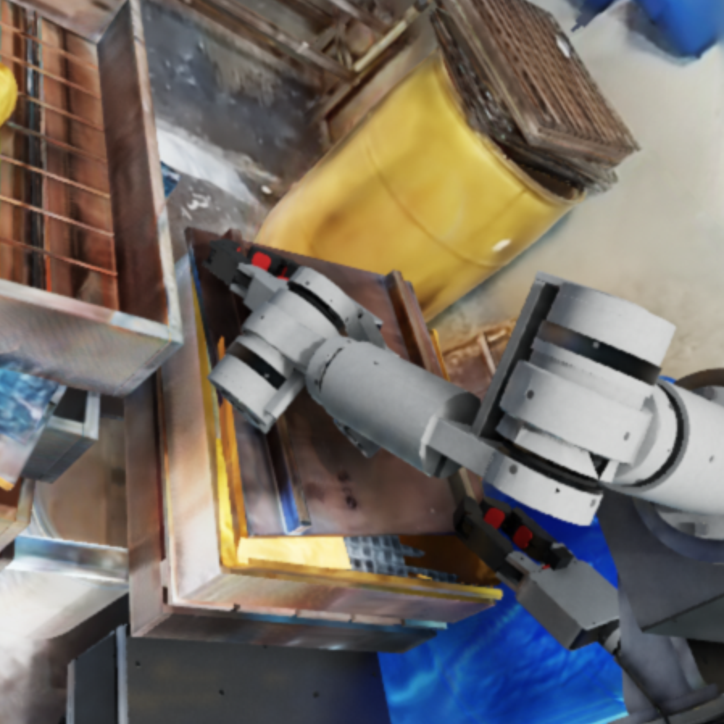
The distance from the camera to the ribbed board at (555, 91) is 2.2 metres.
Between the blue gridded sheet at (4, 389) and the point at (147, 523), the one lying at greater depth is the point at (147, 523).
Of the point at (308, 413) and the point at (47, 102), the camera is closer to the point at (47, 102).
Depth-wise, the point at (536, 76) exceeds the point at (255, 634) by 0.8 metres.
Along the camera's viewing axis, the point at (178, 471) is 1.3 metres out.
The camera is separated from the point at (118, 702) by 1.3 metres.
A straight line from the ribbed board at (555, 91) to the point at (147, 523) would be 1.5 metres long.
